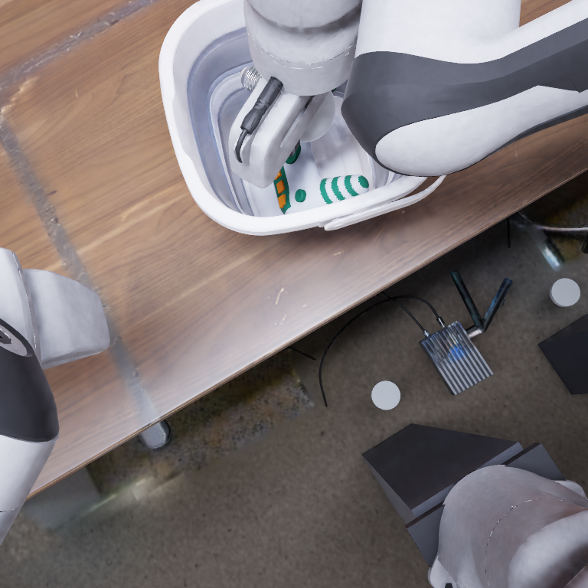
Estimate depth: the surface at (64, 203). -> ~0.793 m
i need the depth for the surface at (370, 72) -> ~0.367 m
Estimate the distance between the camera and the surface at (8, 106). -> ~0.817 m
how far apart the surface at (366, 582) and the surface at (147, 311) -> ~1.049 m
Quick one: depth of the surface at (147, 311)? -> ~0.767 m
